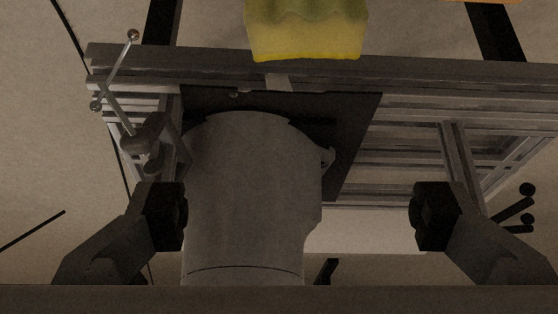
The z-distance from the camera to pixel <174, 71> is 38.1 centimeters.
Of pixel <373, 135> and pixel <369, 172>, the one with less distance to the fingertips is pixel <373, 135>.
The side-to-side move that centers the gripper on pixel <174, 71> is 10.2 centimeters to the left.
